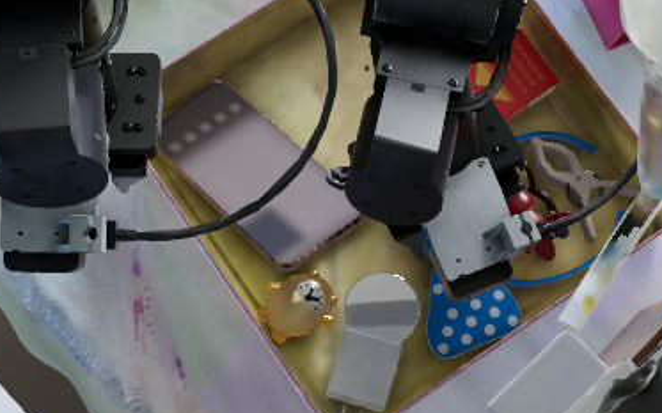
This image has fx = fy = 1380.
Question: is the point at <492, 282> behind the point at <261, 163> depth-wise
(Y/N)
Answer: N

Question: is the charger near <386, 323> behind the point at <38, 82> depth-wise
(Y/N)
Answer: Y

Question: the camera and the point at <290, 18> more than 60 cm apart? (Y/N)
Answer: Y

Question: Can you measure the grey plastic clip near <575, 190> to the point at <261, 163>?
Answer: Close to 22.7 cm.

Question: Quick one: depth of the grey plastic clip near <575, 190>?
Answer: The grey plastic clip near <575, 190> sits about 98.6 cm away.

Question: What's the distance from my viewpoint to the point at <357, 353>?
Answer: Roughly 95.1 cm.

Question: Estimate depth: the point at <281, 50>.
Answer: It's 102.7 cm away.

